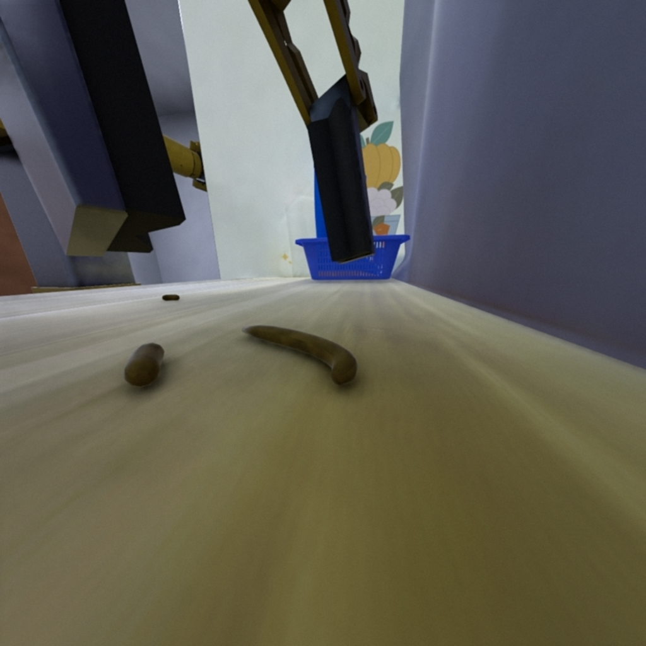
What distance separates the small brown cylinder @ [139, 376] from the camera? Round it. Answer: The camera is 5 centimeters from the small brown cylinder @ [139, 376].
distance camera the blue plastic mesh basket @ [393, 245]
Round it. Answer: Approximately 45 centimeters.
Where along the depth axis is the brown curved cylinder @ [345, 368], counting from the camera? Round it. Answer: The depth is 5 centimeters.
